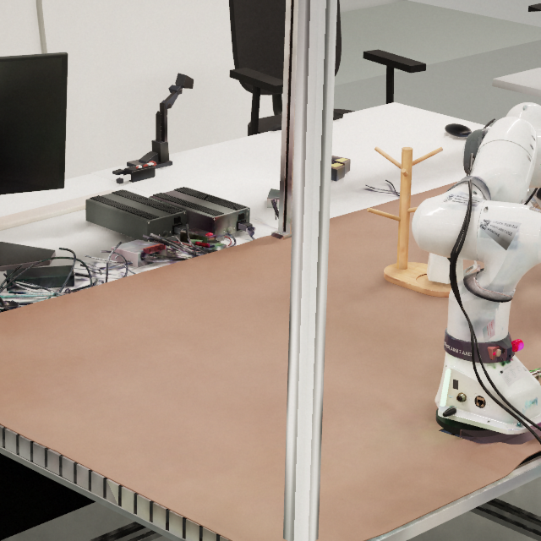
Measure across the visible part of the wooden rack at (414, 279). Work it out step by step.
True size ≈ 31.5 cm
Edge pixels: (402, 147), (411, 289)
Size in pixels = √((411 - 402)² + (289 - 147)²) = 142 px
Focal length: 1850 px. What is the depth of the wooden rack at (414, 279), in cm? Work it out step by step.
Depth = focal length · true size / size in pixels = 1850 · 31.5 / 142 = 410.4 cm
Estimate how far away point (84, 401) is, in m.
3.45
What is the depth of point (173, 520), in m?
3.04
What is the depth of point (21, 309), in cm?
388.1
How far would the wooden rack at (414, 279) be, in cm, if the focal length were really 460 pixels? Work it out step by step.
Depth = focal length · true size / size in pixels = 460 · 31.5 / 142 = 102.0 cm
